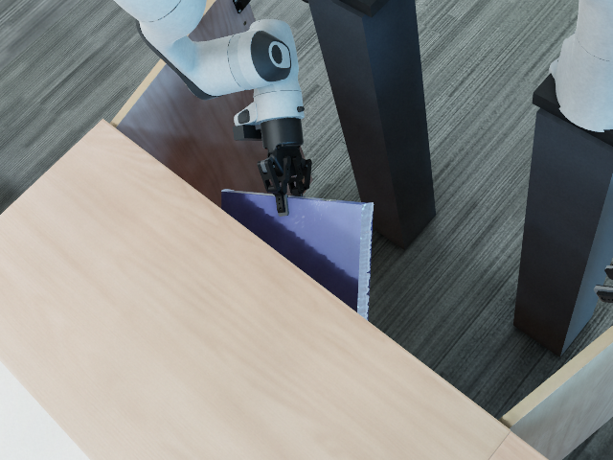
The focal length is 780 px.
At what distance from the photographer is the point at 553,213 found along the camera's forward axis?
55.68 inches

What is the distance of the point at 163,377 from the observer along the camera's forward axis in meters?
1.168

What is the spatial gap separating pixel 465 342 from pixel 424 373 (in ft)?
3.156

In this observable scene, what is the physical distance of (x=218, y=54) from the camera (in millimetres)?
1308

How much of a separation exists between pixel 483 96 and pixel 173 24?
145.5 centimetres

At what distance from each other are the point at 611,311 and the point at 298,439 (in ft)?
3.936

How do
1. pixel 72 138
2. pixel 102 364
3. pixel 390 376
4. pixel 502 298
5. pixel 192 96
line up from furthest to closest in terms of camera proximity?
pixel 72 138
pixel 502 298
pixel 192 96
pixel 102 364
pixel 390 376

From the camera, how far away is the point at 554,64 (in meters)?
1.205

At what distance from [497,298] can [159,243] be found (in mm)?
1092

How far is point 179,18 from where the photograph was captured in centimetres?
110.5

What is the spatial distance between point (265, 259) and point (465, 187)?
114.3cm

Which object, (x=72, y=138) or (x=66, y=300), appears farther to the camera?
(x=72, y=138)

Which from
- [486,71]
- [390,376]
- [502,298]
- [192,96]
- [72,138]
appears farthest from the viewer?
[72,138]

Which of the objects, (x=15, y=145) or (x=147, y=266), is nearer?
(x=147, y=266)

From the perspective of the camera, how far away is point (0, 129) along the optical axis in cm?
268.7

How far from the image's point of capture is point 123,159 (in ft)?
4.521

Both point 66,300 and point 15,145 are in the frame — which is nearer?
point 66,300

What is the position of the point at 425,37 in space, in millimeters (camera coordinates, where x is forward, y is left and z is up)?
(2514, -387, 623)

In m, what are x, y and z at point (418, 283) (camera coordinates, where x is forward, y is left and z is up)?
(2.122, -0.305, -0.146)

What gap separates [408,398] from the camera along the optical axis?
1.082 m

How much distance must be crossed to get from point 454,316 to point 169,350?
106.0 centimetres

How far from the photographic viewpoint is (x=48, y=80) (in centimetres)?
275.5

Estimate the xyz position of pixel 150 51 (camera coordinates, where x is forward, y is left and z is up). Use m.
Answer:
(2.724, 0.547, 0.628)
